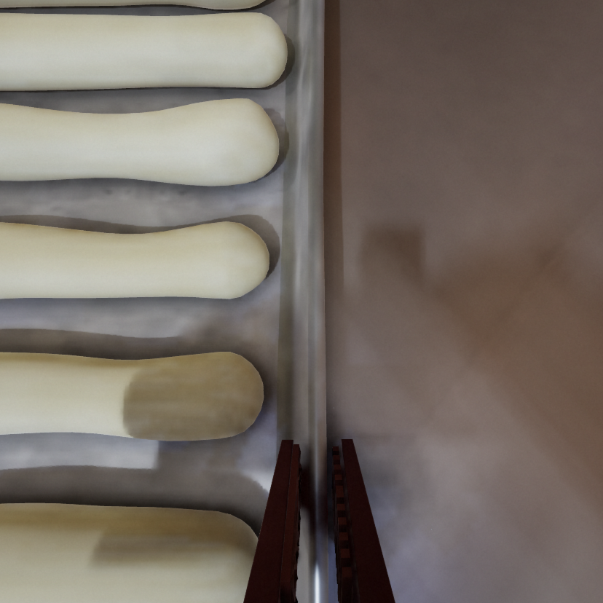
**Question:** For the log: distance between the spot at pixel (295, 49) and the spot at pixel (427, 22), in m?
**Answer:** roughly 0.087 metres

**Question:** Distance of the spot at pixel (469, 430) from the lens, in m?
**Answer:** roughly 0.137 metres

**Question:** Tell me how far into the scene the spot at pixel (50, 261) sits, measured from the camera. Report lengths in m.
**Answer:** roughly 0.123 metres

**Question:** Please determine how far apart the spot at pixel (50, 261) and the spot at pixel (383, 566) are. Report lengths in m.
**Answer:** roughly 0.141 metres

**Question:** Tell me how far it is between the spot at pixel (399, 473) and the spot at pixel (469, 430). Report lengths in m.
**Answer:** roughly 0.036 metres

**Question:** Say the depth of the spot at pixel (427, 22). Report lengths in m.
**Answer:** roughly 0.191 metres

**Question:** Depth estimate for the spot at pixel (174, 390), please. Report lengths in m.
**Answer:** roughly 0.106 metres

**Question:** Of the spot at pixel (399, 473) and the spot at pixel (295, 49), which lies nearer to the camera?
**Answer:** the spot at pixel (399, 473)

